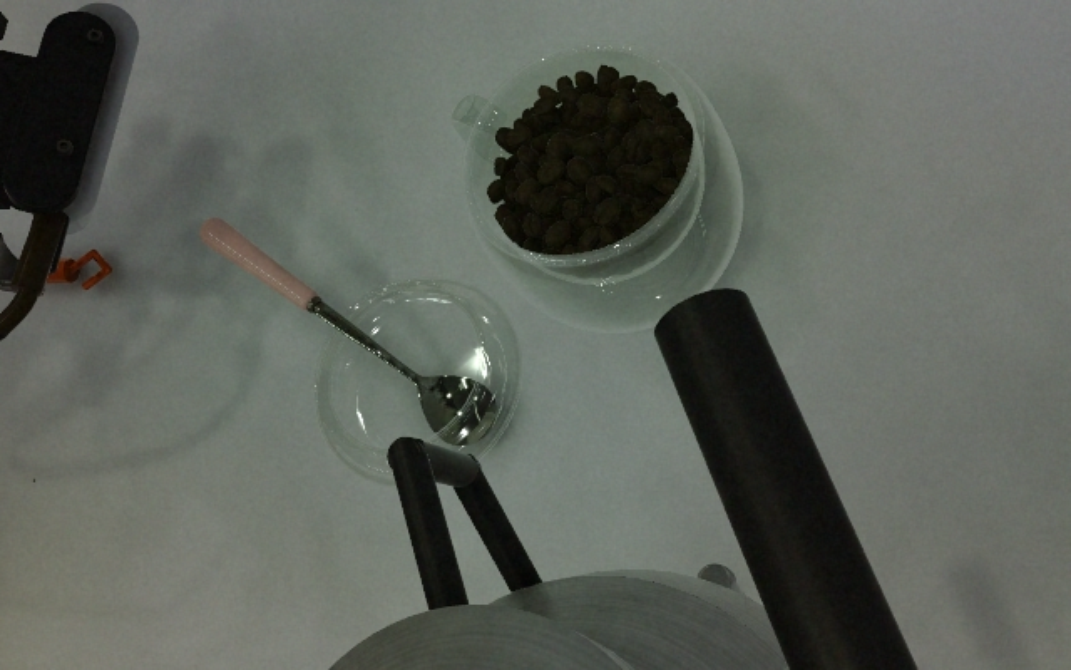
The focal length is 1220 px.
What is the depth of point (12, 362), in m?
0.59
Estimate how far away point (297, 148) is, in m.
0.58
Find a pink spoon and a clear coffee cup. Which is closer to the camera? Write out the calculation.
Pink spoon: pixel (440, 392), depth ≈ 48.7 cm
Clear coffee cup: pixel (571, 293), depth ≈ 42.1 cm
Depths: 42.1 < 48.7
Answer: clear coffee cup
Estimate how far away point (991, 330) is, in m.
0.43
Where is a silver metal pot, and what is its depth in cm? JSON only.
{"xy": [737, 369], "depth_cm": 14.6}
